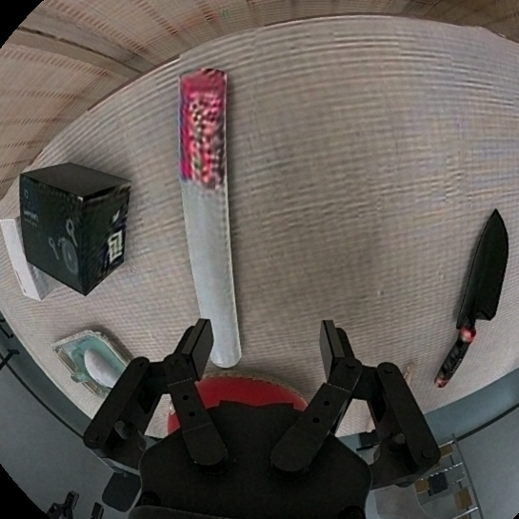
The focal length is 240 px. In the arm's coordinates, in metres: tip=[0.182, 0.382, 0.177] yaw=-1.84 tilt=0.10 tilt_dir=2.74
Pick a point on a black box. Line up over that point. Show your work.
Black box: at (85, 201)
Going straight down, the gripper lands at: (272, 259)
Error right in the image ≈ -0.147 m
Error up in the image ≈ 0.087 m
Image right, in the arm's axes = (cos(yaw), sin(yaw)) = (cos(-1.84), sin(-1.84)) = (-0.266, -0.964)
Image up, in the arm's axes = (-sin(yaw), cos(yaw)) = (0.964, -0.266)
Move = error right × image right + error up × image up = -0.147 × (-0.266, -0.964) + 0.087 × (0.964, -0.266) = (0.123, 0.119) m
New position = tip + move = (0.182, 0.382) + (0.123, 0.119) = (0.305, 0.501) m
Length of the move = √(0.123² + 0.119²) = 0.171 m
Already lined up (within 0.02 m)? 0.171 ≥ 0.02, so no
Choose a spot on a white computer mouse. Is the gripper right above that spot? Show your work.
White computer mouse: at (106, 369)
Going straight down, the gripper lands at: (272, 259)
Error right in the image ≈ -0.308 m
Error up in the image ≈ -0.211 m
Image right, in the arm's axes = (cos(yaw), sin(yaw)) = (cos(-1.84), sin(-1.84)) = (-0.266, -0.964)
Image up, in the arm's axes = (-sin(yaw), cos(yaw)) = (0.964, -0.266)
Move = error right × image right + error up × image up = -0.308 × (-0.266, -0.964) + (-0.211) × (0.964, -0.266) = (-0.121, 0.353) m
New position = tip + move = (0.182, 0.382) + (-0.121, 0.353) = (0.061, 0.735) m
Length of the move = √((-0.121)² + 0.353²) = 0.373 m
Lined up (within 0.02 m)? 0.373 ≥ 0.02, so no
